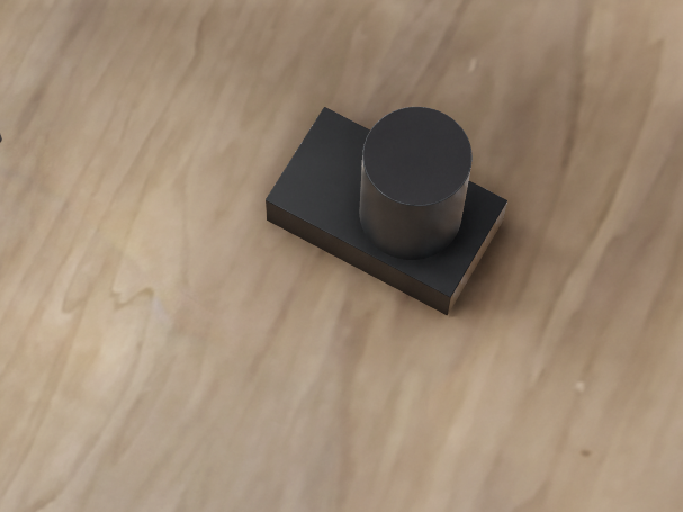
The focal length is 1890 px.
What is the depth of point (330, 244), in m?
1.044
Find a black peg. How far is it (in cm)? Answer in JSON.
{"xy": [384, 222], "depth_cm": 98.7}
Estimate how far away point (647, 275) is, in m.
1.047
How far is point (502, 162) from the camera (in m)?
1.073
